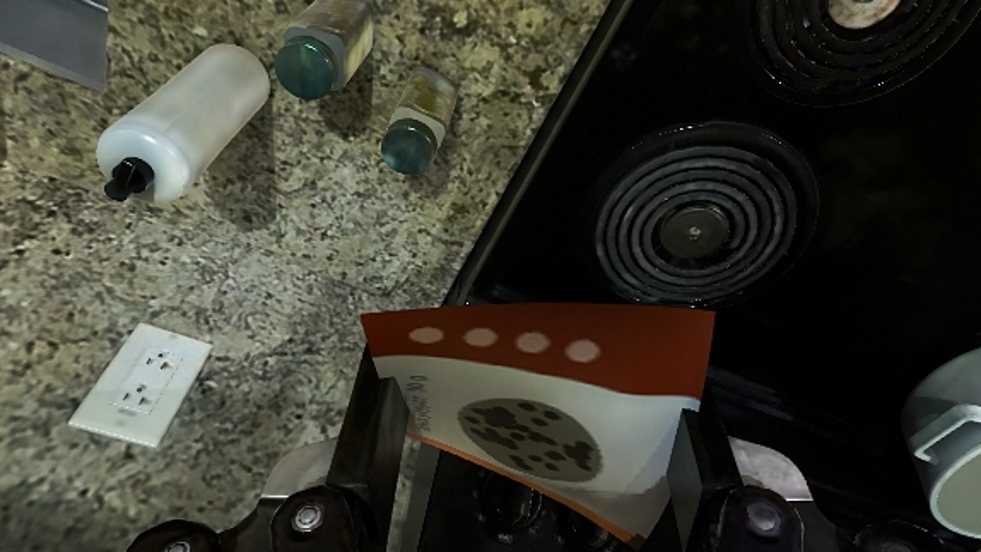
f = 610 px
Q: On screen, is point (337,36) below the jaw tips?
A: No.
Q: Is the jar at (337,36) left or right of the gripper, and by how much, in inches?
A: Looks like 5.5 in left.
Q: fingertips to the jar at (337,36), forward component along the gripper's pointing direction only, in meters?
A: 0.369 m in the pointing direction.
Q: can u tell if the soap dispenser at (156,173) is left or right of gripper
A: Hmm, left.
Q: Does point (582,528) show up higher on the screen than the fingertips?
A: No.
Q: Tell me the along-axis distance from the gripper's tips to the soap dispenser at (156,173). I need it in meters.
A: 0.288 m in the pointing direction.
